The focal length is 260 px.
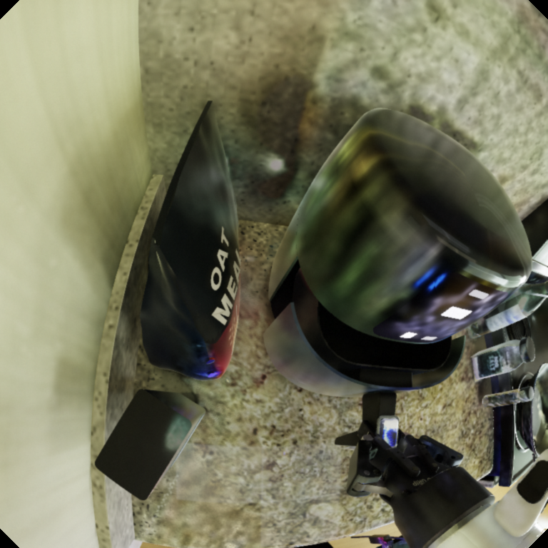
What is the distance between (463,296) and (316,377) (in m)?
0.18

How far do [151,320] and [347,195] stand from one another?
0.23 m

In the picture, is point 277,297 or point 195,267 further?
point 277,297

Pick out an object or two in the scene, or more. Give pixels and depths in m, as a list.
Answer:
- black air fryer (364, 244): 0.189 m
- small container (485, 363): 0.427 m
- small jar (504, 399): 0.366 m
- dark carton (153, 419): 0.160 m

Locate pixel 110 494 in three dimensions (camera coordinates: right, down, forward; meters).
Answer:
(-0.197, 0.265, 0.184)

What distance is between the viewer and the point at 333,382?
0.26m

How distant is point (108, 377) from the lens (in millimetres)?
241

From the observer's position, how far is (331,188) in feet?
0.73

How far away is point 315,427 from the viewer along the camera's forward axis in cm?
35.7

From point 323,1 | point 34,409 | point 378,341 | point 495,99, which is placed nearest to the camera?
point 34,409

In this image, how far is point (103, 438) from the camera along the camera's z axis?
0.21 meters

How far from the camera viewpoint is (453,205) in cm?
15.5

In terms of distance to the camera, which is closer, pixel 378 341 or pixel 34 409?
pixel 34 409

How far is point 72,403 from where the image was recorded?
0.18 meters

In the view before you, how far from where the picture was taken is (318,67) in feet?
0.76

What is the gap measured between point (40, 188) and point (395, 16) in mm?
374

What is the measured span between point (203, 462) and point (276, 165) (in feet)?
1.53

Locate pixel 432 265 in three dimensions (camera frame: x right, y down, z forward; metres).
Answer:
(0.114, -0.006, 0.161)
